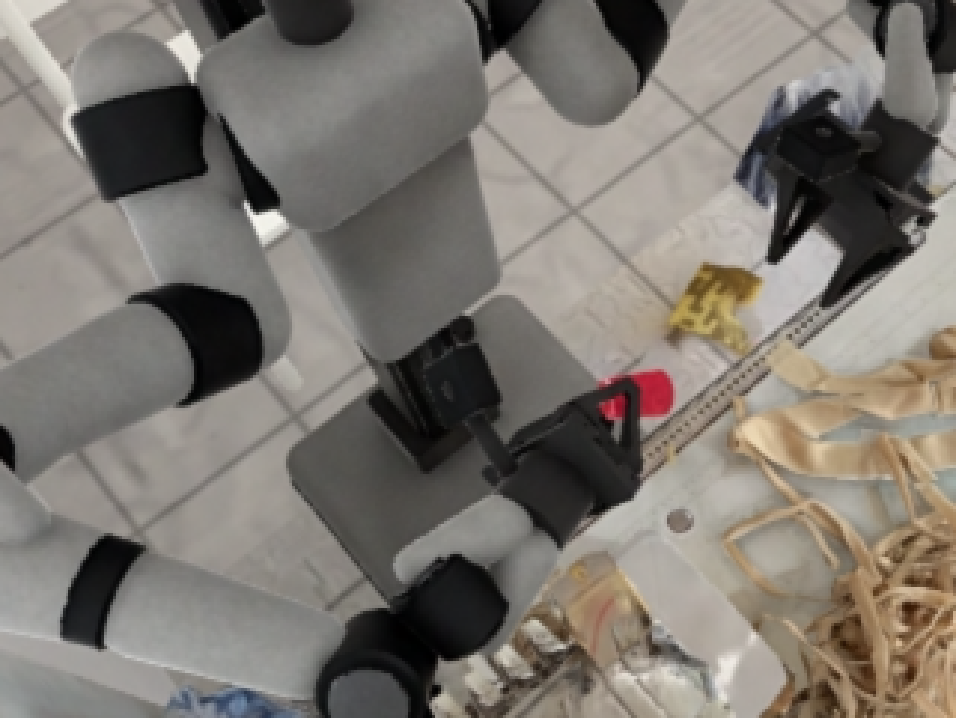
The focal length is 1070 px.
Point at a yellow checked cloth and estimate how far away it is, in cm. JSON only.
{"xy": [713, 311], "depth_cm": 193.6}
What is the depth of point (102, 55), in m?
0.73
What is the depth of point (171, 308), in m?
0.76
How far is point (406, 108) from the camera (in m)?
0.80
